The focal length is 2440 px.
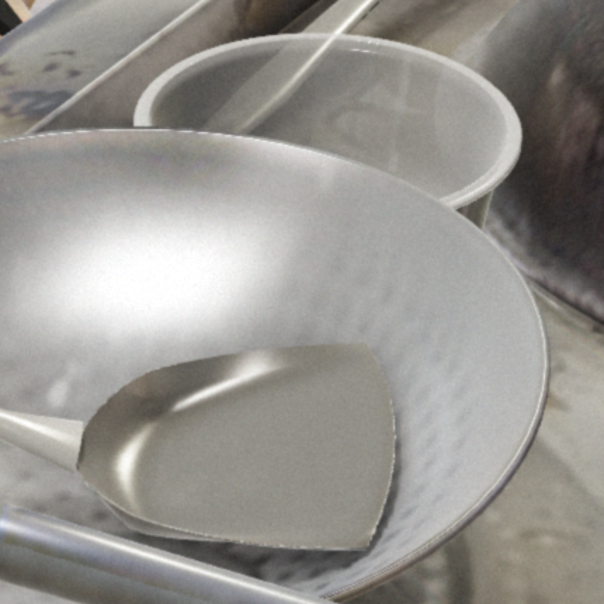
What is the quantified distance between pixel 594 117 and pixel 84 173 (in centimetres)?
21.2

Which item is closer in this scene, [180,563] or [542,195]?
[180,563]

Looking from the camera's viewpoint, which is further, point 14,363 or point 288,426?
point 14,363

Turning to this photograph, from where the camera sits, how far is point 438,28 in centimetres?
113.8

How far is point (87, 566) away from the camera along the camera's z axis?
2.067 feet

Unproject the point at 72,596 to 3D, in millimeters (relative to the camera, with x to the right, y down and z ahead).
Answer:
(-60, 77, 634)

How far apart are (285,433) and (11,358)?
0.12 metres

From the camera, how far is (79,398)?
850 mm

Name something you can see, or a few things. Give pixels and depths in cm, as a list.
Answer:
- steel wok spatula (325, 474): 77.5 cm

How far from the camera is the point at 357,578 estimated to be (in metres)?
0.72

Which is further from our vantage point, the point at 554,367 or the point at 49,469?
the point at 554,367

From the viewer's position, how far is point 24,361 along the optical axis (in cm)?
85.5

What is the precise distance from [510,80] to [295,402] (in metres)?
0.27

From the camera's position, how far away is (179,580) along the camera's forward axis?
63.4 cm

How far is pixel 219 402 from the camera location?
2.685ft

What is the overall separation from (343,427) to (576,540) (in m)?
0.10

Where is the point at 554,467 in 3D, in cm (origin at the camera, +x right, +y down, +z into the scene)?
(9.0, 5.9, 87.1)

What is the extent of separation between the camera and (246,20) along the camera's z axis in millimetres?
1100
